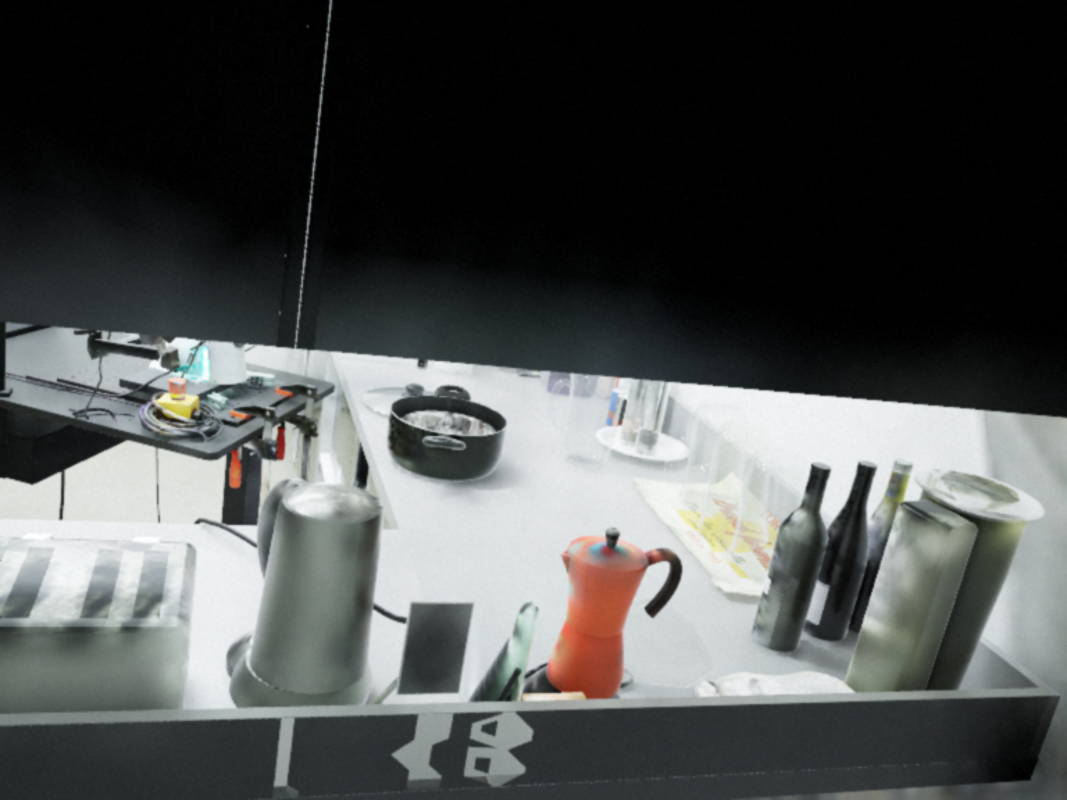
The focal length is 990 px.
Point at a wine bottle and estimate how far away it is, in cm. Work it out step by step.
Location: (777, 620)
Endpoints: (771, 649), (822, 464)
Apparent size = sqrt((822 - 771)^2 + (649 - 464)^2) = 192 px
Real size: about 30.5 cm
Distance = focal length * real size / apparent size = 990 * 30.5 / 192 = 157.3 cm
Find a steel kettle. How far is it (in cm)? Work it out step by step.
Location: (341, 531)
Endpoints: (302, 692), (324, 483)
Apparent size = sqrt((324 - 302)^2 + (692 - 483)^2) = 210 px
Real size: about 24.5 cm
Distance = focal length * real size / apparent size = 990 * 24.5 / 210 = 115.5 cm
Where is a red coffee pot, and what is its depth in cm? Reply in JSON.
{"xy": [603, 620], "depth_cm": 123.0}
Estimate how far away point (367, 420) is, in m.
2.24
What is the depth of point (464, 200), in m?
0.90
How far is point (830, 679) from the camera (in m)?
1.38
